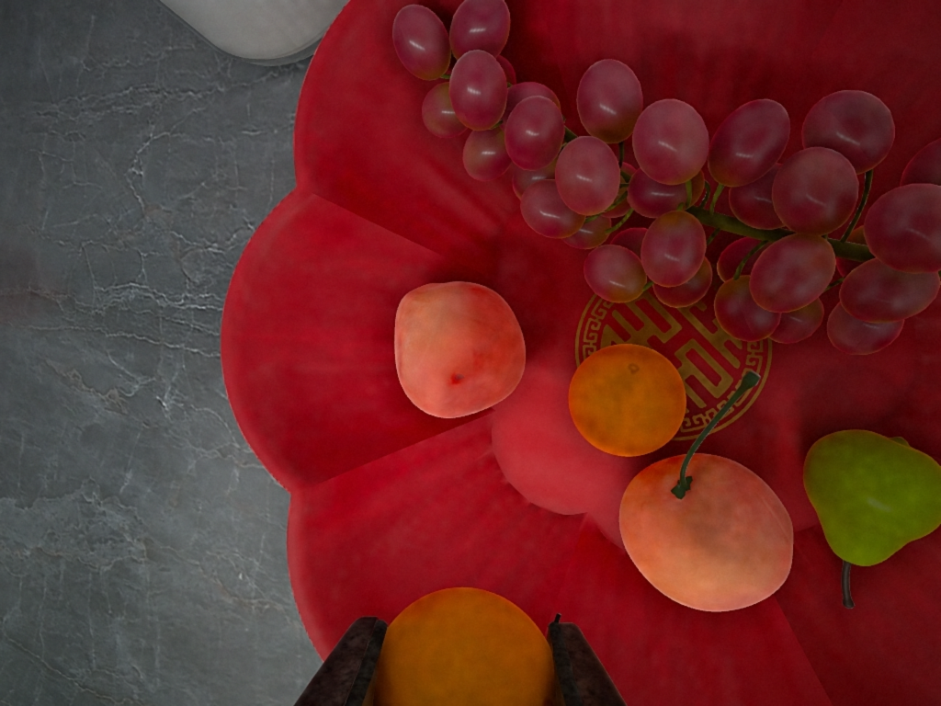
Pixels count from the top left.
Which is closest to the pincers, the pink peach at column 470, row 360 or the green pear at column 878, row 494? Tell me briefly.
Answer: Should be the pink peach.
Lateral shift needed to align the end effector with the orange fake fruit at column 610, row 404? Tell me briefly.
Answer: Something like 3.7 cm right.
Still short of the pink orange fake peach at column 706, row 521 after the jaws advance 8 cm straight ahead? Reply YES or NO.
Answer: NO
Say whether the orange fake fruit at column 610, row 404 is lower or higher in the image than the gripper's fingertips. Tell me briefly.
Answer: The orange fake fruit at column 610, row 404 is higher in the image.
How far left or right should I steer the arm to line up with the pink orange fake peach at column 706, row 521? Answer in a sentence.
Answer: It's 5.8 cm right.
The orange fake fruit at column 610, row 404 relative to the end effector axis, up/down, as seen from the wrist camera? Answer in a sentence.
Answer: It's 2.1 cm up.
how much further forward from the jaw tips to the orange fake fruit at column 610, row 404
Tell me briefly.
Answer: 5.6 cm forward.
